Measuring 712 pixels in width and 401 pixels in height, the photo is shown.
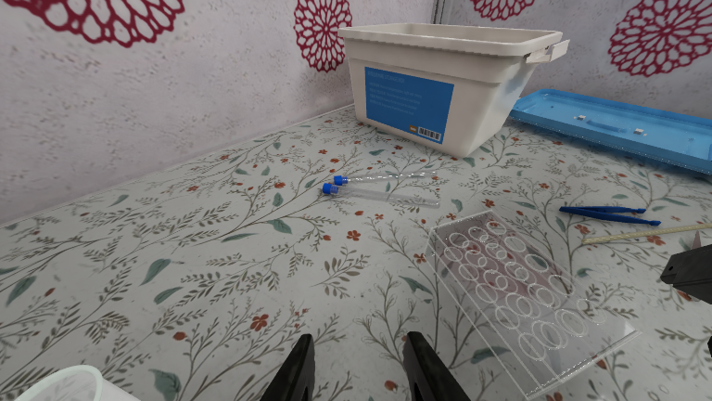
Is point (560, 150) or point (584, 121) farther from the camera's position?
point (584, 121)

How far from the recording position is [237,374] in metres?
0.176

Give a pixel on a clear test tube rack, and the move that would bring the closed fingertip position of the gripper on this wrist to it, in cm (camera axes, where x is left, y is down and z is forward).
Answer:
(529, 329), offset (-11.4, 3.0, 6.6)

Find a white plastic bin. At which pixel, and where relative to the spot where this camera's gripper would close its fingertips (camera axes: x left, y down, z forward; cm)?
(404, 95), offset (-8.5, -24.3, 33.2)

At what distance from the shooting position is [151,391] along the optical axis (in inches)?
6.65

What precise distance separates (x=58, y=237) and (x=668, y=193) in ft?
2.633

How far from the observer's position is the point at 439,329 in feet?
0.657

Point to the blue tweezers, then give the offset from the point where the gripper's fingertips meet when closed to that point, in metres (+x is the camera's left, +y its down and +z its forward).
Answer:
(600, 213), offset (-0.303, -0.040, 0.205)

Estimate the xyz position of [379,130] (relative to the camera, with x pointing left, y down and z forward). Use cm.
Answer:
(-5.1, -15.0, 51.2)

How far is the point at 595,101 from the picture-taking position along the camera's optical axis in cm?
57.2

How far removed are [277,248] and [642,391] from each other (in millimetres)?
317

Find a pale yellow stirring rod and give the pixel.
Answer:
(629, 235)

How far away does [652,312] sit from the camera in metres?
0.212

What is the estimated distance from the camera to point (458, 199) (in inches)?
13.12

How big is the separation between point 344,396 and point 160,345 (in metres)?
0.152

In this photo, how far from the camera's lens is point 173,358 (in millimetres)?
184

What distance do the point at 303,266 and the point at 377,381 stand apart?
0.120 metres

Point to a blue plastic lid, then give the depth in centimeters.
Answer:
[657, 126], 49.5 centimeters

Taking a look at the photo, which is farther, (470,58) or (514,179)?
(514,179)

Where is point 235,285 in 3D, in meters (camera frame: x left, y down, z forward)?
(0.118, 0.082, 0.232)

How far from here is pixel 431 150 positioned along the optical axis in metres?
0.441

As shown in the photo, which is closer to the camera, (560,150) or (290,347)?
(290,347)
